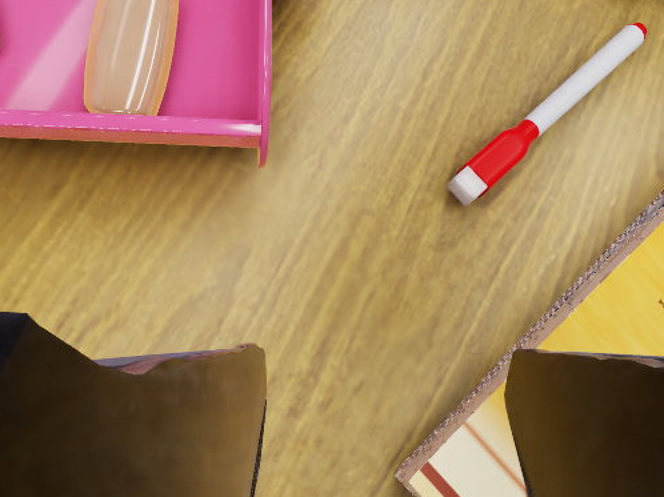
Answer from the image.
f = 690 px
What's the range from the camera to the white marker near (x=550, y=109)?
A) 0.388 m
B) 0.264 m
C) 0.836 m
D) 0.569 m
B
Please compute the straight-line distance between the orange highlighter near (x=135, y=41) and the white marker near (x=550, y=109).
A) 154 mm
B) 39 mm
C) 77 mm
A
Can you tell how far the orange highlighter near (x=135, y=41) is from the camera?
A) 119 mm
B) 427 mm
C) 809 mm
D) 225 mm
D
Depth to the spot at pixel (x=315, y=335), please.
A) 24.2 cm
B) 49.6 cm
A
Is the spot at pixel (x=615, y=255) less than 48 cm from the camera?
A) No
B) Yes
B
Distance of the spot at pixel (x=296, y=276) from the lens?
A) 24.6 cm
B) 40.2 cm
A
